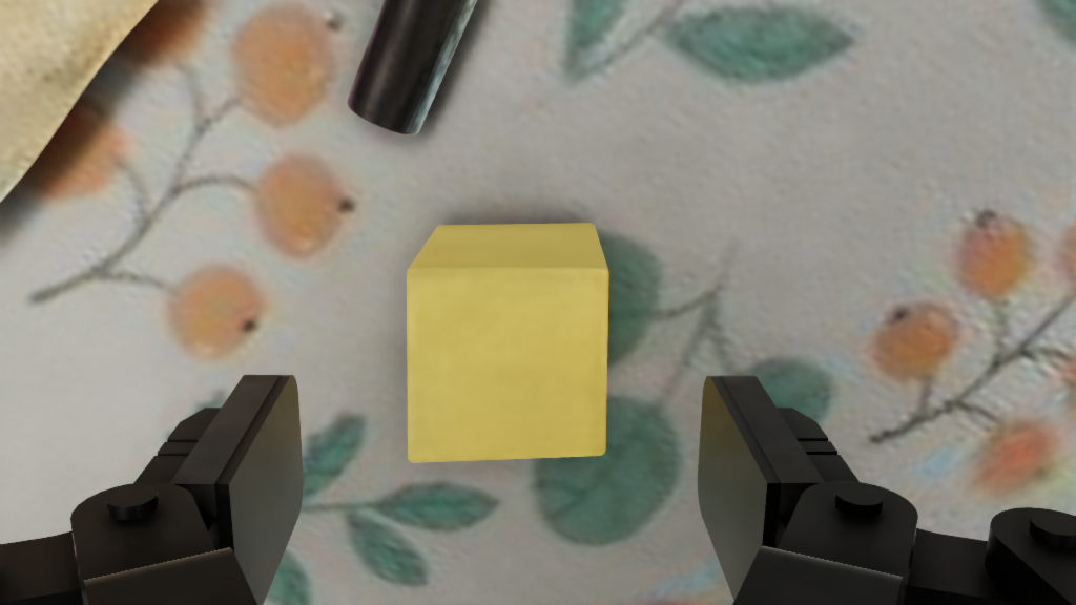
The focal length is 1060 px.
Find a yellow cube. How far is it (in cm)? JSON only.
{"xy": [493, 353], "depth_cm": 17.9}
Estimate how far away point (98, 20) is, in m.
0.177
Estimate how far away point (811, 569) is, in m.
0.090
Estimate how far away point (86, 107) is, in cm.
20.0
